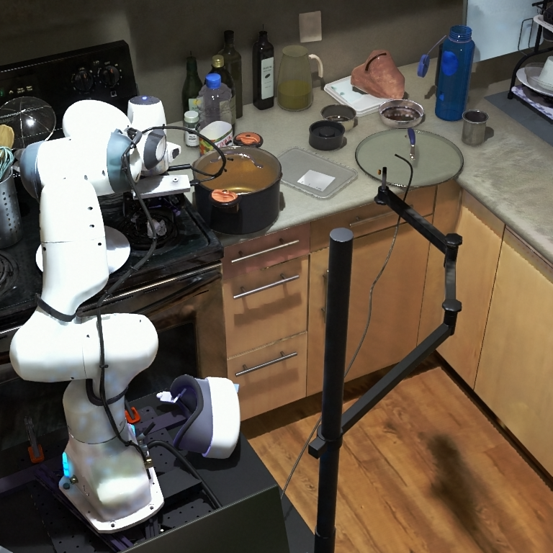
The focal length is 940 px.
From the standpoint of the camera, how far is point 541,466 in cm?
292.7

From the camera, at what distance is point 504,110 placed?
2913 millimetres

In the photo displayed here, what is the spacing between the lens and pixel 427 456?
2978 millimetres

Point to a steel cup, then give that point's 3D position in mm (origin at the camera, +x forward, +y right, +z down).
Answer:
[474, 128], at (2721, 573, -427)

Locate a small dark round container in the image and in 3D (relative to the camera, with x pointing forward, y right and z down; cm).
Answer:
[324, 135], at (271.2, 13.8, -40.7)

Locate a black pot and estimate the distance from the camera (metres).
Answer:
(258, 215), 2.397 metres

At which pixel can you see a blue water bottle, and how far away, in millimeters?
[452,81], 2778 millimeters

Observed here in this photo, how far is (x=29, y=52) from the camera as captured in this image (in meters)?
2.527

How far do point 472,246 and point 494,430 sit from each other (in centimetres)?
66.0

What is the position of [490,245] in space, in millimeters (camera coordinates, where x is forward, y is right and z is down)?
(2703, 614, -88)

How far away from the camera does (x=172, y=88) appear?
2.794 meters

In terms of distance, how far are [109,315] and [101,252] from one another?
0.118m

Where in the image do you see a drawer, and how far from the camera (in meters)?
(271, 297), 2.666 meters

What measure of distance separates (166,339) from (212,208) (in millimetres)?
353

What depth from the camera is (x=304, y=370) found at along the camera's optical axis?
291.3cm

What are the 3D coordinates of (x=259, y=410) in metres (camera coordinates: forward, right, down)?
(2.926, -0.053, 0.417)

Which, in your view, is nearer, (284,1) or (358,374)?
(284,1)

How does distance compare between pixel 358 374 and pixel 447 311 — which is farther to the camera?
pixel 358 374

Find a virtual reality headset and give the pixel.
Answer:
(212,436)

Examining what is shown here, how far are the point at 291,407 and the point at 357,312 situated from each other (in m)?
0.465

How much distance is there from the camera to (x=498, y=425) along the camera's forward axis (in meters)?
3.077

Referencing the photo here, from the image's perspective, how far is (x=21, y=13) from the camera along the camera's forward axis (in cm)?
245.5

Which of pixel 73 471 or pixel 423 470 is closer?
pixel 73 471
